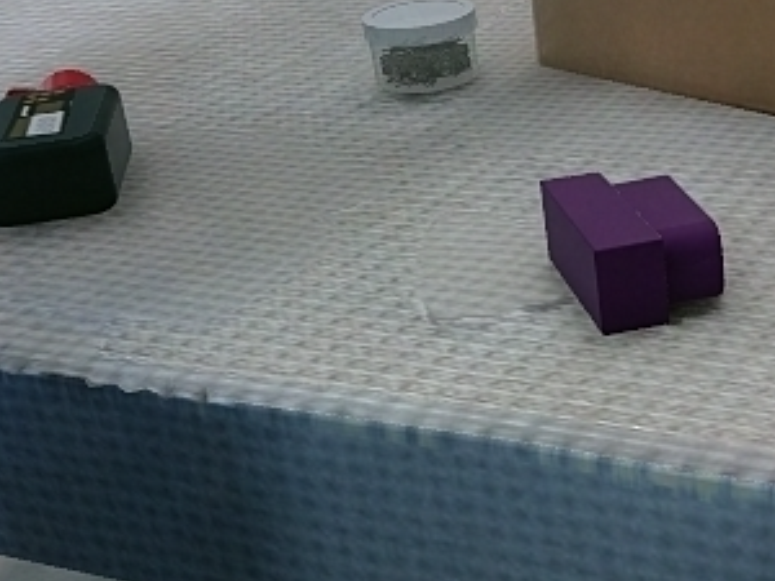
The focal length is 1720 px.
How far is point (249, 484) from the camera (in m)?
0.486
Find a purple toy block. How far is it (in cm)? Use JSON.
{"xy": [618, 251], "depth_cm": 47.8}
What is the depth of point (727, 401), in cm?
44.6
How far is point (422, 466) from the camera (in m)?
0.455
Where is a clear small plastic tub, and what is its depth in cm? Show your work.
Position in the image: (417, 78)
Edges: (374, 71), (477, 58)
Span in the image = sqrt((477 - 374)^2 + (71 - 58)^2) = 104 px
Real span: about 4.3 cm
Depth = focal length * real span / span in the image = 1720 * 4.3 / 104 = 71.1 cm
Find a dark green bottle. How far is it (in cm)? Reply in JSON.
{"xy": [81, 145], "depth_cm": 60.2}
